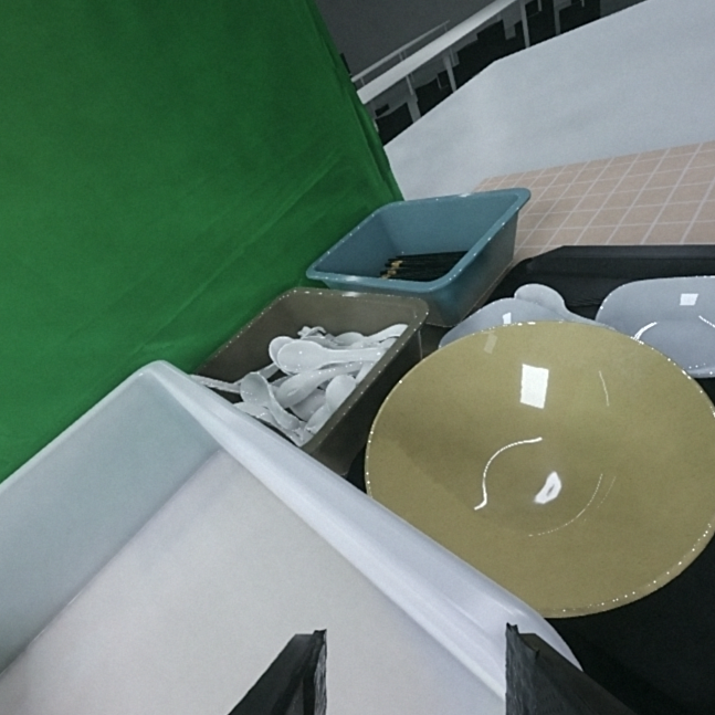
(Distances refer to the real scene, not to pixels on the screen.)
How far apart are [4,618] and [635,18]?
2112mm

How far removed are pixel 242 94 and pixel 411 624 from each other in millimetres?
634

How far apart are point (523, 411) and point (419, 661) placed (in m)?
0.203

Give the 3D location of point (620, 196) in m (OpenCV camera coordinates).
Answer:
(0.391, -0.237, 0.520)

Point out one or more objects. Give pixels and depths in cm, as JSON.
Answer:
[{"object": "blue box", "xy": [449, 224], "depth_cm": 58.6}, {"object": "white spoon", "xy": [312, 358], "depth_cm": 46.0}]

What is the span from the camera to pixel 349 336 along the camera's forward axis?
20.27 inches

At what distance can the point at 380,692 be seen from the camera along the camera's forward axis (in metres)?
0.231

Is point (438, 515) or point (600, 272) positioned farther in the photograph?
point (600, 272)

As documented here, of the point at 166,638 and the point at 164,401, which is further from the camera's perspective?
the point at 164,401

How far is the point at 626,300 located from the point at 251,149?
0.511 m

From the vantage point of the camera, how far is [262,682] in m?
0.059

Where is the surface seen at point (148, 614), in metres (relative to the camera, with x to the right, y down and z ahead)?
(-0.207, 0.259, 0.365)

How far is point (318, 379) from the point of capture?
1.400ft

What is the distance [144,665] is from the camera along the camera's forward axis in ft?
1.073

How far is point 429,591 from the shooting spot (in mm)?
134

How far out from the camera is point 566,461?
0.884 feet

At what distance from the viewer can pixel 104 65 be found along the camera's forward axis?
0.421m

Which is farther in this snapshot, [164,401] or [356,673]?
[164,401]
